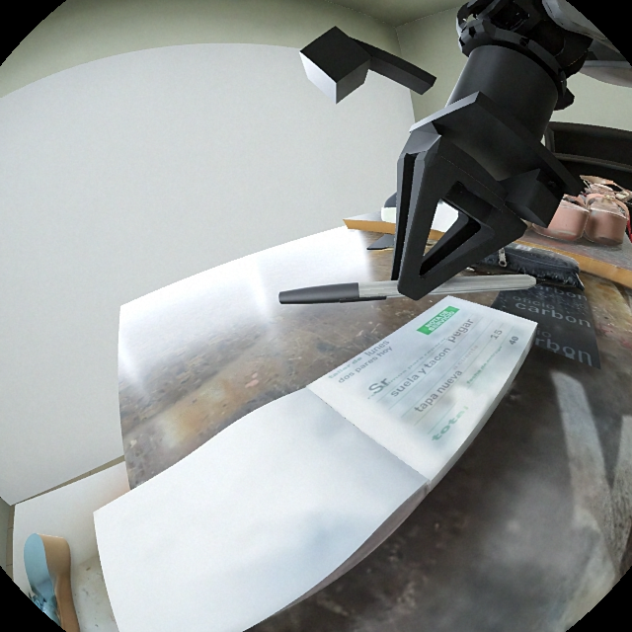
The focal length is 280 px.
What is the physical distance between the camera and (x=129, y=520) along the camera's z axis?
3.77 inches

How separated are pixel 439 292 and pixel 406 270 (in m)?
0.029

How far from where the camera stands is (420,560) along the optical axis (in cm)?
7.5

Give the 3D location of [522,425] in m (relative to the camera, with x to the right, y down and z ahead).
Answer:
(0.118, 0.062, 0.119)

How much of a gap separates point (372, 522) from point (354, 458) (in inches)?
1.37

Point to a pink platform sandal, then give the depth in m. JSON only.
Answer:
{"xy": [607, 230], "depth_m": 0.255}

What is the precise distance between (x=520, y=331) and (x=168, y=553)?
10.19 inches

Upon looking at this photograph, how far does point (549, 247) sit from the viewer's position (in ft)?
0.956

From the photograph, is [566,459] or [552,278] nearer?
[566,459]

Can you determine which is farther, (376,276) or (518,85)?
(376,276)

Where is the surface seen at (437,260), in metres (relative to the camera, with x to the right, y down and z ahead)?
(0.073, -0.033, 0.153)

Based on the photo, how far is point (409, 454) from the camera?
114 mm

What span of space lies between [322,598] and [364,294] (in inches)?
6.07

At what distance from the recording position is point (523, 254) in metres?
0.270

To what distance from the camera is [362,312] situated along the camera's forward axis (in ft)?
0.878

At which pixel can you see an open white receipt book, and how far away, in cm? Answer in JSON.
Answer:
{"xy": [157, 548], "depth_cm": 8.3}

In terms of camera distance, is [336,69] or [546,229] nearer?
[336,69]

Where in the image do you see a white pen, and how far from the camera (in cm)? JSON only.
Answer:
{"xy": [456, 284], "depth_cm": 15.1}

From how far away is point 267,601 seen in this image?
0.061 metres

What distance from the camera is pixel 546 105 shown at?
0.075 meters
